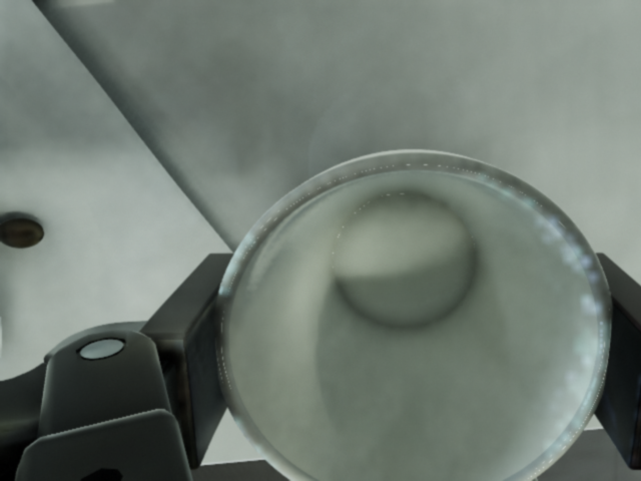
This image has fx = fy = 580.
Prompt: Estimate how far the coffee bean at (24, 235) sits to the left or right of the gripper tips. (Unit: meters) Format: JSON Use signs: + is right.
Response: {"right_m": -0.097}

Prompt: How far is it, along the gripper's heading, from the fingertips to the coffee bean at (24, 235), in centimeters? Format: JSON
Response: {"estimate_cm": 3.1}

